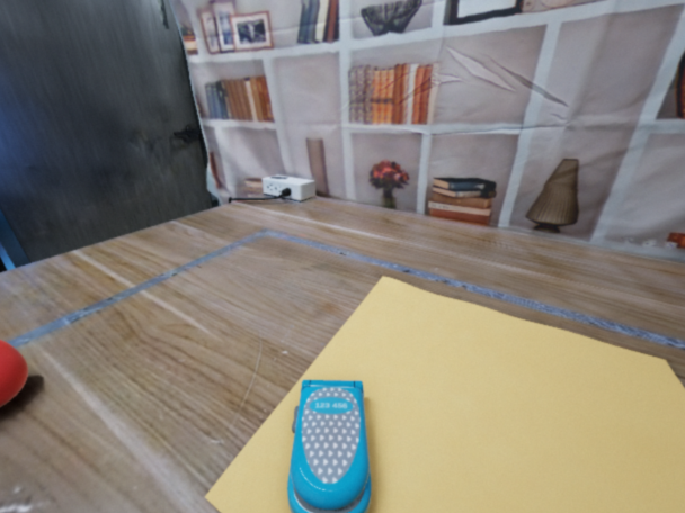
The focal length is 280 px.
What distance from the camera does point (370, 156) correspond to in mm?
666

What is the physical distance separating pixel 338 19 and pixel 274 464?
0.728 metres

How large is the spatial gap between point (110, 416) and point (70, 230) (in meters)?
1.684

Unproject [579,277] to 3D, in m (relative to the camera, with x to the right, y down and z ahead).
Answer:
(0.354, 0.031, 0.433)

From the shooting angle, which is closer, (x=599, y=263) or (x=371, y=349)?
(x=371, y=349)

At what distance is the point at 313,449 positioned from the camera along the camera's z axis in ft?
0.590

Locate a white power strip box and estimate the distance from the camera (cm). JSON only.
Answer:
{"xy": [302, 190], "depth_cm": 73.7}

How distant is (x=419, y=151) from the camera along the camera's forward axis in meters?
0.606

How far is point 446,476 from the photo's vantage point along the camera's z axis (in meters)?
0.195

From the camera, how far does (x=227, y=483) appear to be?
0.186 m

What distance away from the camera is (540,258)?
0.486 m

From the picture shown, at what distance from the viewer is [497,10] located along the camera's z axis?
18.13 inches

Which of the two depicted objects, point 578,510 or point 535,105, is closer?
point 578,510

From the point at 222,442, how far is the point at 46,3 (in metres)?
1.900

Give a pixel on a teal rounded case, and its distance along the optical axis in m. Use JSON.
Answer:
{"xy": [344, 473], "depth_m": 0.170}

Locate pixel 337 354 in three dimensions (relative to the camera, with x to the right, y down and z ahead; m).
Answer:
(-0.006, 0.099, 0.285)

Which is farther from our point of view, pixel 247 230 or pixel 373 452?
pixel 247 230

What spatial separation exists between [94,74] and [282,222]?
1509 mm

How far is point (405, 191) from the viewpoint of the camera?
66.5cm
